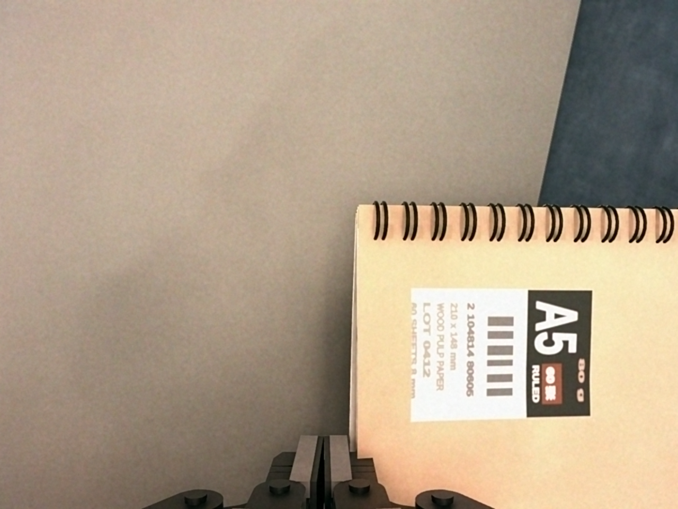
How far is the spot at (95,3) from where the picture was taken?
22.4 centimetres
Answer this for the image: the spot at (164,1) closer to the camera than the spot at (622,4)?
yes
What distance is the spot at (471,72) from the camera at?
24.7 centimetres
